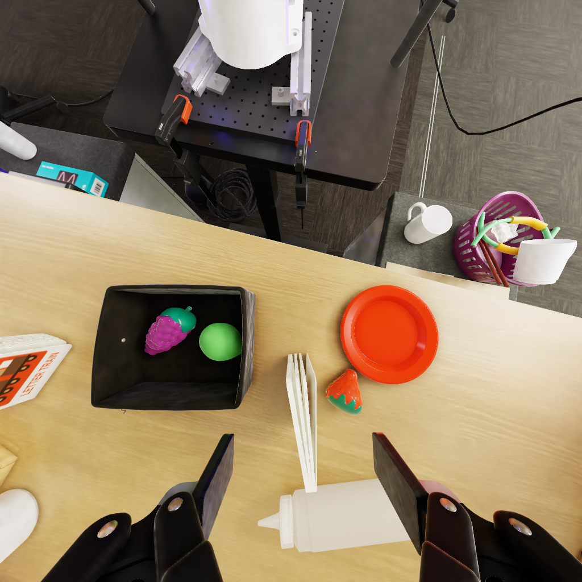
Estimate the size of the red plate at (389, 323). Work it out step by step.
Real span ~ 13.7 cm
Endpoints: (389, 285), (389, 384)
Span in the image = 384 - 285 = 99 px
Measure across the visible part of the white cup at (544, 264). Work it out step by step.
Real span ~ 9.9 cm
Endpoints: (544, 239), (544, 284)
Span in the image = 284 - 239 = 45 px
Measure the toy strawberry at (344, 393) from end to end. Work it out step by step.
Real span ~ 4.4 cm
Endpoints: (326, 397), (359, 390)
Span in the image = sqrt((359 - 326)**2 + (397 - 390)**2) = 34 px
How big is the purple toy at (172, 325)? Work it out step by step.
Real span ~ 8.2 cm
Endpoints: (144, 351), (192, 308)
Span in the image = sqrt((192 - 144)**2 + (351 - 308)**2) = 64 px
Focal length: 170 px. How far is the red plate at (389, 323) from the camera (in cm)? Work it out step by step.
Depth = focal length * real span / span in the image = 170 * 13.7 / 99 = 23.5 cm
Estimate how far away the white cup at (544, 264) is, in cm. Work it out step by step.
Depth = focal length * real span / span in the image = 170 * 9.9 / 45 = 37.4 cm
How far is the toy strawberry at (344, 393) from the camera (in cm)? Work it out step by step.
Depth = focal length * real span / span in the image = 170 * 4.4 / 34 = 22.0 cm
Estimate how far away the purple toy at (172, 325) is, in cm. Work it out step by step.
Depth = focal length * real span / span in the image = 170 * 8.2 / 64 = 21.8 cm
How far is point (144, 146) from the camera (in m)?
1.165
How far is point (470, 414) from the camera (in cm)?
24.4
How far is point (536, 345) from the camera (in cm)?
25.4
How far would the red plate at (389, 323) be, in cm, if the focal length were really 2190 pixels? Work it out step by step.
Depth = focal length * real span / span in the image = 2190 * 13.7 / 99 = 303.1 cm
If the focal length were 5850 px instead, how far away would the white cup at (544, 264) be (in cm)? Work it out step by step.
Depth = focal length * real span / span in the image = 5850 * 9.9 / 45 = 1287.0 cm
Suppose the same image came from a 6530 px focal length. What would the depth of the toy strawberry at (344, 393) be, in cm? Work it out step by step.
Depth = focal length * real span / span in the image = 6530 * 4.4 / 34 = 845.1 cm
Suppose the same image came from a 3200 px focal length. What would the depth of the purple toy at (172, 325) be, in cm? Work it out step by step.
Depth = focal length * real span / span in the image = 3200 * 8.2 / 64 = 410.0 cm
